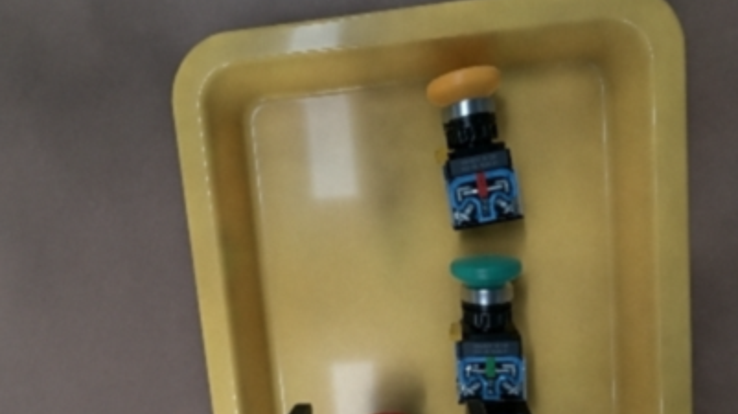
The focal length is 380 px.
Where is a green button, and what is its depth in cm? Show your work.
Position in the image: (494, 339)
Edge pixels: (483, 254), (489, 404)
Span in pixels = sqrt((489 - 483)^2 + (404 - 254)^2) = 150 px
True span: about 8.1 cm
Depth = focal length * true span / span in pixels = 380 * 8.1 / 150 = 20.5 cm
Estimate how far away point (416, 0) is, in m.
0.220
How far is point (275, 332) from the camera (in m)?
0.242
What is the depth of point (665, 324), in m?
0.194
